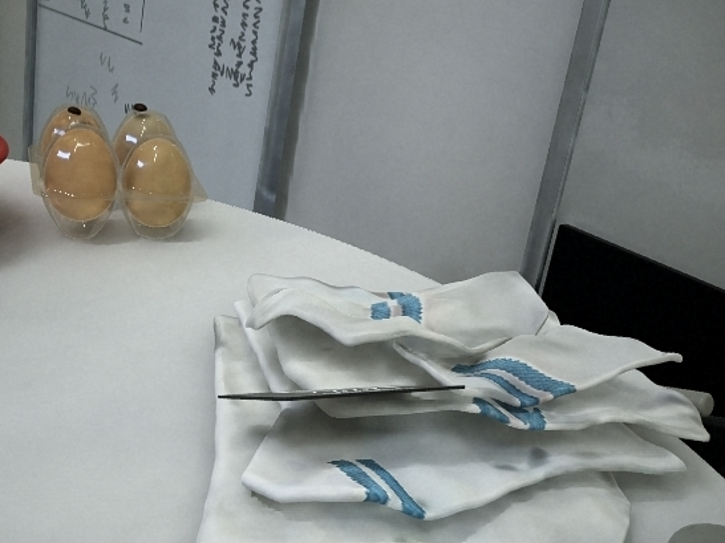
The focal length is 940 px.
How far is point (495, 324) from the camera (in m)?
0.411
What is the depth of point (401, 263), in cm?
90.8
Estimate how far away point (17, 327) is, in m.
0.450
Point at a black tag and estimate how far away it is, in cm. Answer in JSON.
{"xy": [271, 397], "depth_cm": 30.9}
